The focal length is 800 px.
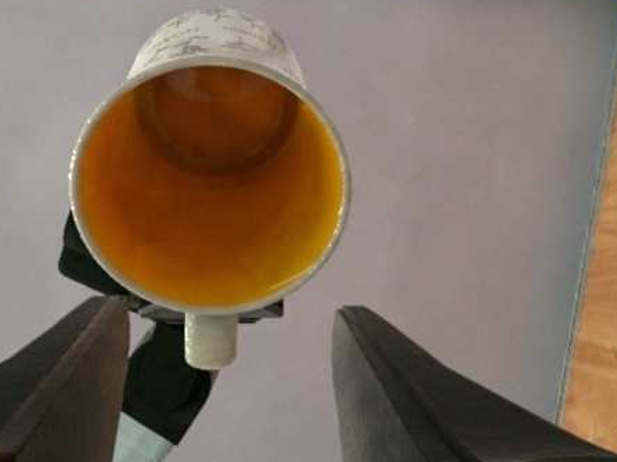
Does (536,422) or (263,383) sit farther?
(263,383)

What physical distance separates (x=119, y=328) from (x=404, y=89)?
2.815ft

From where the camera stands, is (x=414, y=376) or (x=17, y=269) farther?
(x=17, y=269)

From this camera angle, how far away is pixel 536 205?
95.3 centimetres

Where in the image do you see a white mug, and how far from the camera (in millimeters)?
(256, 172), 354 millimeters

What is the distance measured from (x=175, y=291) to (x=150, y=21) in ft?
2.47

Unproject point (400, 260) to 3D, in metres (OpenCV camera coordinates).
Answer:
(0.106, 0.034, 0.942)

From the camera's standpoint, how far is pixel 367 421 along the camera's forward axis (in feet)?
0.38

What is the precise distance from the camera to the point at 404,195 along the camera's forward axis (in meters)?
0.95

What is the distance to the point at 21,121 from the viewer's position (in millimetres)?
938

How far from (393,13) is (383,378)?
910 mm

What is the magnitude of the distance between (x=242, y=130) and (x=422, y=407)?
0.890 ft

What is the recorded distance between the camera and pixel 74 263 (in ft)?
1.66

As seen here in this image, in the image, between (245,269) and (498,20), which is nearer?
(245,269)

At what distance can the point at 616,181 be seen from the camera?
851 mm

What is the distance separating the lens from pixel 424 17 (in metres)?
0.97

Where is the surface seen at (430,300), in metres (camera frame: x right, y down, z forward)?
(0.140, 0.080, 0.939)

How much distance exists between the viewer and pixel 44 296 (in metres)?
0.92
